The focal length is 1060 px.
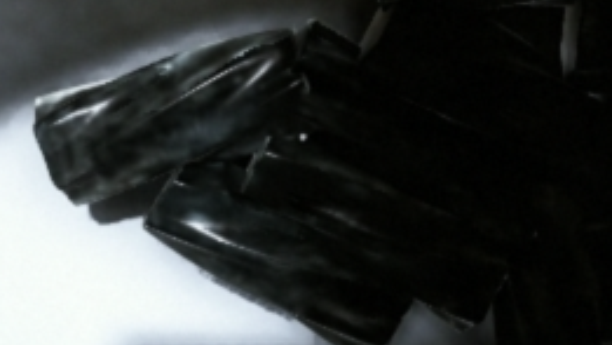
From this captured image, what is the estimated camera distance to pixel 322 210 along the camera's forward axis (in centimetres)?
15.7

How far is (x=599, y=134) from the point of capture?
15.1cm

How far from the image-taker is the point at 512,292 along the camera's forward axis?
0.161m

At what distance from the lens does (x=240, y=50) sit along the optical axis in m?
0.154

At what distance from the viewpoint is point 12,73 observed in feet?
0.558

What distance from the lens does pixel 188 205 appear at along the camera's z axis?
0.514 ft

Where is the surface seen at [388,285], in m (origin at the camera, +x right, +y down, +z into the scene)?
(0.013, 0.017, 0.160)

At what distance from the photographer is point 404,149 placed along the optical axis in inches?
6.02

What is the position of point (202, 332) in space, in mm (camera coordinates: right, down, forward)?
(-17, 27, 177)

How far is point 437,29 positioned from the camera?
0.490 feet

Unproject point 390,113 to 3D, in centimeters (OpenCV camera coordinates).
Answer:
(1.2, -0.8, 15.4)

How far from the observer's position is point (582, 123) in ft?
0.499

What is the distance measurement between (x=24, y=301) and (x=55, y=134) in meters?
0.037
